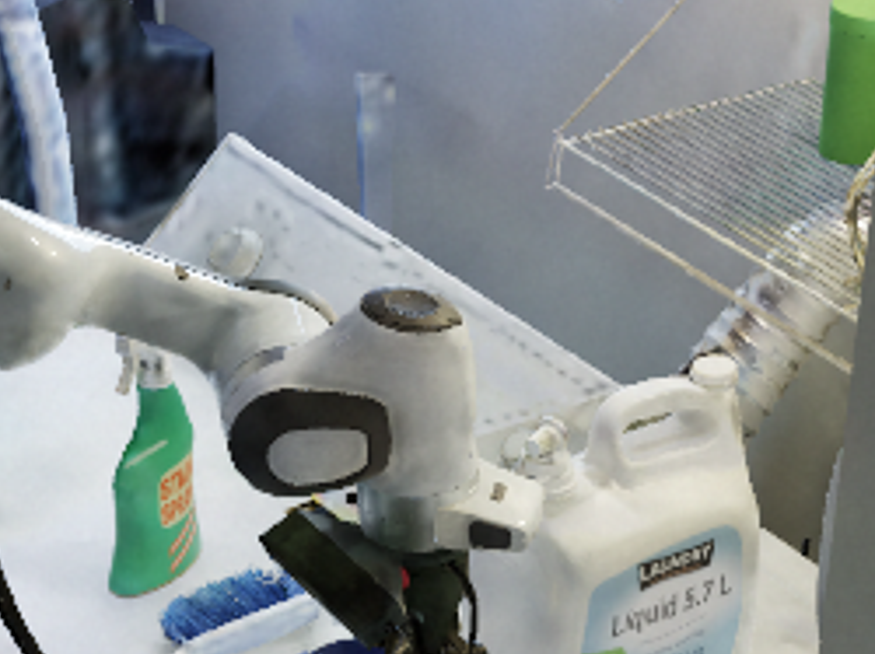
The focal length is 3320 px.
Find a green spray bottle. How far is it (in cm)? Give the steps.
Position in the image: (155, 522)
Edge pixels: (155, 388), (155, 590)
Apparent span = 590 - 388 = 202 px
Physical span ≈ 19.5 cm
Distance from the camera = focal length × physical span / apparent span = 3320 × 19.5 / 202 = 320.5 cm
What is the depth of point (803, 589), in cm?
290.6
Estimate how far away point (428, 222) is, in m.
3.79
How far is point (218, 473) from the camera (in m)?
3.27
